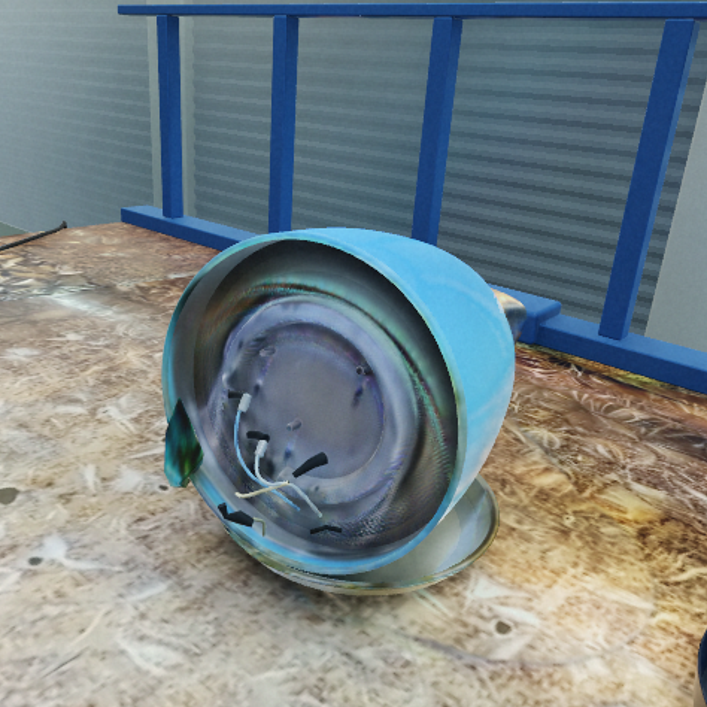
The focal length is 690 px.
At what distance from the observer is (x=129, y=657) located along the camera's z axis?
28.4 cm

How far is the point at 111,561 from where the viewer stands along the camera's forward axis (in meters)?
0.337

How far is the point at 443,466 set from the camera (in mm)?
297

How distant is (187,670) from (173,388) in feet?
0.426

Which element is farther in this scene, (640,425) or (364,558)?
(640,425)

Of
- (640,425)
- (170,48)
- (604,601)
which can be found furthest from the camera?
(170,48)

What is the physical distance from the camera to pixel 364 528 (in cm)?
32.2

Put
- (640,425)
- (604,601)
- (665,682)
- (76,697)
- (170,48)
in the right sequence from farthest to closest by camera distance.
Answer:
(170,48) → (640,425) → (604,601) → (665,682) → (76,697)

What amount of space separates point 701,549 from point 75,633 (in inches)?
12.78

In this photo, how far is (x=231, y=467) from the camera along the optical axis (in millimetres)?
355

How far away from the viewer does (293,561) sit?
322 millimetres

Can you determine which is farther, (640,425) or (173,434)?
(640,425)

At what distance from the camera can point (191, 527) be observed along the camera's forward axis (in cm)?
36.7

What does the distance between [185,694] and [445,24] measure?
619mm

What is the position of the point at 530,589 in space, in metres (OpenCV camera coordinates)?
(0.087, 0.117, 0.340)

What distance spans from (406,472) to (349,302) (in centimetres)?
7.9

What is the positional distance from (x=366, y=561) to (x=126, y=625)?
108 millimetres

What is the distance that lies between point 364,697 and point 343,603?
5.3 centimetres

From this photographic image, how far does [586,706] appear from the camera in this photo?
0.277 m

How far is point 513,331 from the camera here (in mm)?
383

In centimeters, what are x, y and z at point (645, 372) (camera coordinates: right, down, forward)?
(26.0, 1.7, 61.3)

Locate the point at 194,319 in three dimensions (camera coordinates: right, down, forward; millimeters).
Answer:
(-78, -16, 339)
